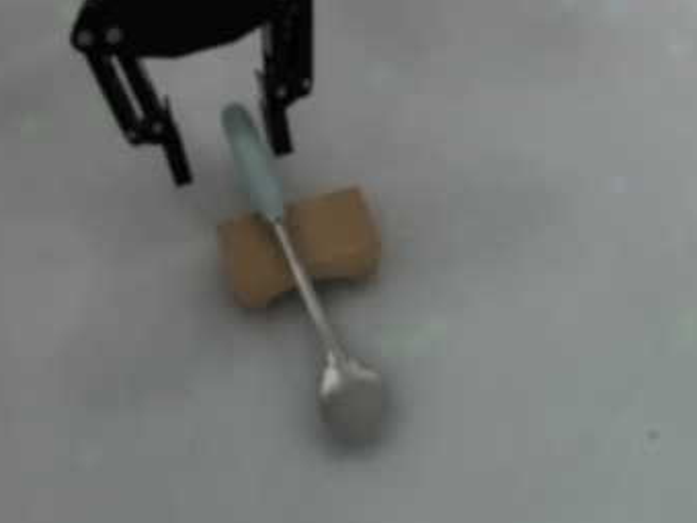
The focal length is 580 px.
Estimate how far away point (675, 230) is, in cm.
26.9
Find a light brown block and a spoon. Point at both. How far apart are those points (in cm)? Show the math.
Light brown block: pixel (351, 245), depth ~ 21.9 cm
Spoon: pixel (349, 398), depth ~ 19.6 cm
Gap in the image plane ~ 5.3 cm
Depth gap = 21.9 - 19.6 = 2.3 cm
Straight-line distance = sqrt(gap in the image plane**2 + depth gap**2) = sqrt(5.3**2 + 2.3**2) = 5.8 cm
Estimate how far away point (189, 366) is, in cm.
22.0
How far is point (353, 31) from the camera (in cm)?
30.8
